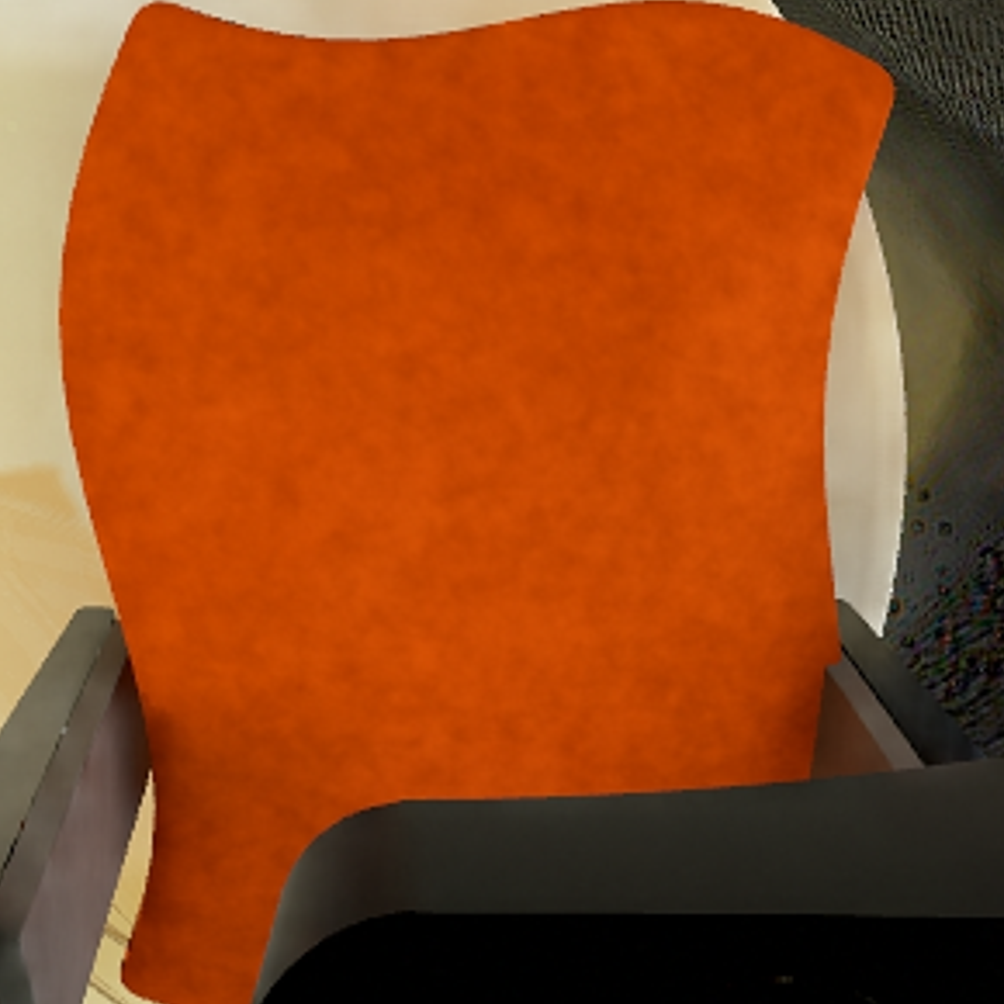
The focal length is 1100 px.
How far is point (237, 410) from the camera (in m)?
0.097
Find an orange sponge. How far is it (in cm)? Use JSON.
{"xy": [431, 330], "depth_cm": 9.6}
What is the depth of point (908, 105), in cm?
26.0
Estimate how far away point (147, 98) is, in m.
0.093
